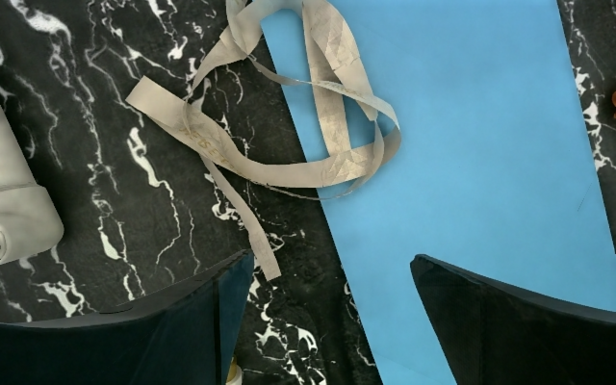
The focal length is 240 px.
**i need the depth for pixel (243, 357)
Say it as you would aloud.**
nine inches

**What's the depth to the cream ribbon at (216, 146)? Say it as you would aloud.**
eight inches

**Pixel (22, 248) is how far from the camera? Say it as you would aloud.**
seven inches

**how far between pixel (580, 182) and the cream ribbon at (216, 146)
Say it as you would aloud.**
thirteen inches

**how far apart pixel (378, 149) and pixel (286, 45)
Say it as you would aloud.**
five inches

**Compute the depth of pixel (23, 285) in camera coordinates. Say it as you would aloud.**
eight inches

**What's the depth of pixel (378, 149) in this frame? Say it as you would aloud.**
eight inches

